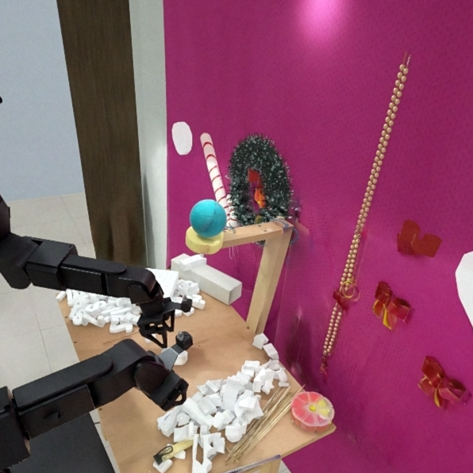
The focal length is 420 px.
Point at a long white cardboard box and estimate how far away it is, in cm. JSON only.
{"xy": [221, 282], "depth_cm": 137.9}
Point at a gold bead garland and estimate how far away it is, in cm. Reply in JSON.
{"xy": [339, 297], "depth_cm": 107.4}
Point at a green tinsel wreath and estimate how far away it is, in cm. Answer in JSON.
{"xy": [244, 170], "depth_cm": 122.4}
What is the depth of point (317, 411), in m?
1.02
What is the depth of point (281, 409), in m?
1.04
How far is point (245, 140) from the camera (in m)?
1.22
